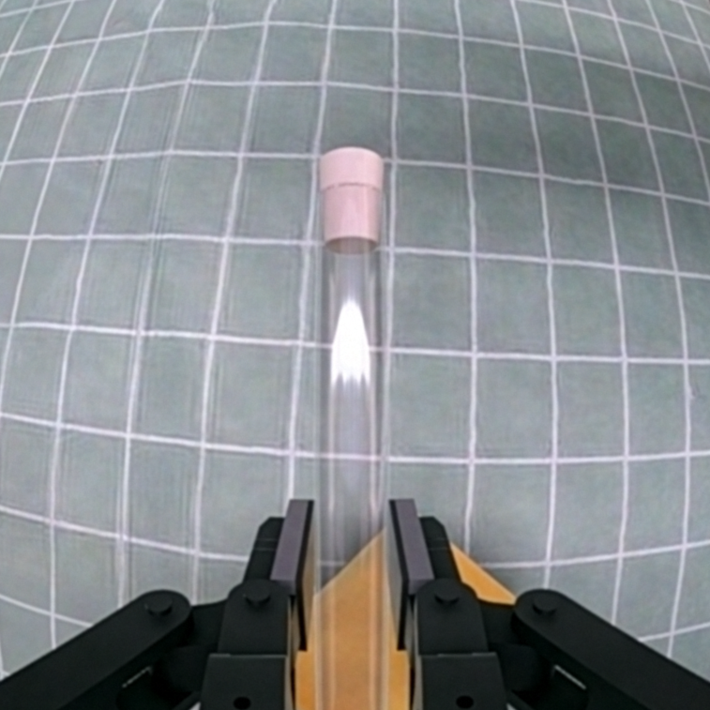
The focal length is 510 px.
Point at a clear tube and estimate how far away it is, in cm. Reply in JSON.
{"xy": [357, 526], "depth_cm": 11.8}
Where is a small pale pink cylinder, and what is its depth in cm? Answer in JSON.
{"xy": [339, 163], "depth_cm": 14.2}
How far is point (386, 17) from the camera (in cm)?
27.4
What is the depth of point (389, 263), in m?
0.234
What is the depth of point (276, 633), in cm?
7.6
